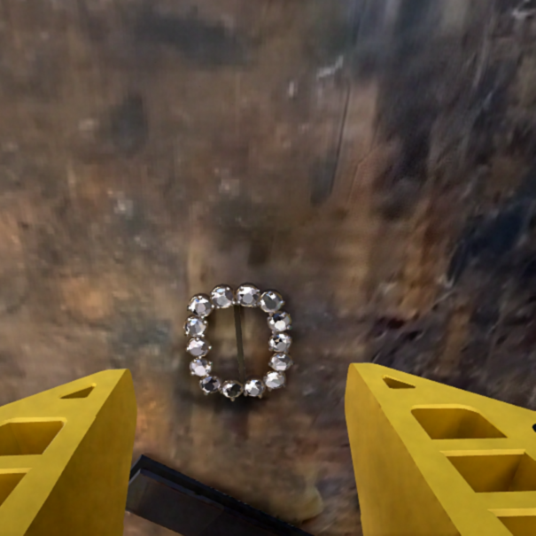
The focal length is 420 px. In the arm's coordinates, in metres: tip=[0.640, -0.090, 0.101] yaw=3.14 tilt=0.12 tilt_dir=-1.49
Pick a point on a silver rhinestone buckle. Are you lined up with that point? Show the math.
Silver rhinestone buckle: pixel (220, 298)
Spot straight below the gripper: (241, 344)
Error right in the picture ~ -0.005 m
Error up in the picture ~ 0.015 m
Picture right, in the arm's axes = (cos(yaw), sin(yaw)) = (cos(3.14), sin(3.14)) = (-1.000, 0.002)
Picture up, in the arm's axes = (-sin(yaw), cos(yaw)) = (-0.002, -1.000)
Move = error right * picture right + error up * picture up = -0.005 * (-1.000, 0.002) + 0.015 * (-0.002, -1.000) = (0.005, -0.015) m
Target = tip + move = (0.640, -0.090) + (0.005, -0.015) = (0.645, -0.105) m
Length of the move = sqrt(0.005**2 + (-0.015)**2) = 0.016 m
Lined up (within 0.02 m)? 0.016 < 0.02, so yes
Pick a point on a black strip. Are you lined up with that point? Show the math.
Black strip: pixel (143, 461)
Spot straight below the gripper: (241, 344)
Error right in the picture ~ -0.027 m
Error up in the picture ~ -0.036 m
Picture right, in the arm's axes = (cos(yaw), sin(yaw)) = (cos(3.14), sin(3.14)) = (-1.000, 0.002)
Picture up, in the arm's axes = (-sin(yaw), cos(yaw)) = (-0.002, -1.000)
Move = error right * picture right + error up * picture up = -0.027 * (-1.000, 0.002) + (-0.036) * (-0.002, -1.000) = (0.027, 0.036) m
Target = tip + move = (0.640, -0.090) + (0.027, 0.036) = (0.667, -0.054) m
Length of the move = sqrt(0.027**2 + 0.036**2) = 0.045 m
Lined up (within 0.02 m)? 0.045 >= 0.02, so no
